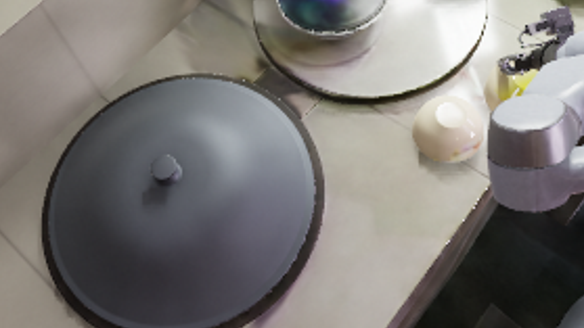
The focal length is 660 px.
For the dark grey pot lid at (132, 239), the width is 0.5 m.
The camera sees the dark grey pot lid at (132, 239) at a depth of 1.2 m.
